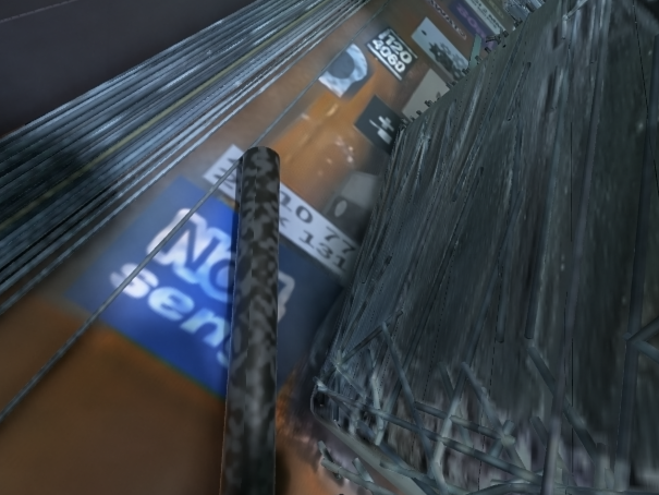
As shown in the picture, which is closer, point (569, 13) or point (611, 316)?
point (611, 316)

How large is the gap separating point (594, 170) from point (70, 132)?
0.574 feet

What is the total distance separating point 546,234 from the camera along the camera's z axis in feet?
0.33

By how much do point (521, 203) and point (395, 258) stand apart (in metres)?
0.05

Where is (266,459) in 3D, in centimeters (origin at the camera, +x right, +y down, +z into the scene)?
(-2.2, 7.1, 10.8)

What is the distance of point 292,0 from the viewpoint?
23.5cm

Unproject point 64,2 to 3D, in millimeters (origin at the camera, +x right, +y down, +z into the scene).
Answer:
(-86, -79, 105)

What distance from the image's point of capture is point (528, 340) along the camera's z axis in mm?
86

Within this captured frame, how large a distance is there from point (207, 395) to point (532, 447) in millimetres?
102

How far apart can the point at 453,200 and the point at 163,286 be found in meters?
0.12

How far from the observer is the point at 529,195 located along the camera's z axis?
11.4 cm

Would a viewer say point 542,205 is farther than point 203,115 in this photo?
No

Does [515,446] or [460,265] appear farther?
[460,265]

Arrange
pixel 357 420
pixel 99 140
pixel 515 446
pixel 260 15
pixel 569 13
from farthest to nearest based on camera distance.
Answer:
pixel 260 15 → pixel 569 13 → pixel 99 140 → pixel 357 420 → pixel 515 446

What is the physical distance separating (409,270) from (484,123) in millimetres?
79

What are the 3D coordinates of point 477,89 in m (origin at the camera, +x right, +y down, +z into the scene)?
(0.077, -0.083, 0.192)

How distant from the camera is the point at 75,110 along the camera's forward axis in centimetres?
13.0

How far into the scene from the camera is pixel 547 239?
0.10m

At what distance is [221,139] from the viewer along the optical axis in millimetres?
172

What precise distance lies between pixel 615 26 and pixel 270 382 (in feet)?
0.57

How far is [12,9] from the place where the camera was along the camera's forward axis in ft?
0.30

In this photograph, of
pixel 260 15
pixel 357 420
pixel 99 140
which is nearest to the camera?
pixel 357 420

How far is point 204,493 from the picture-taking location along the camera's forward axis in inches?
4.33
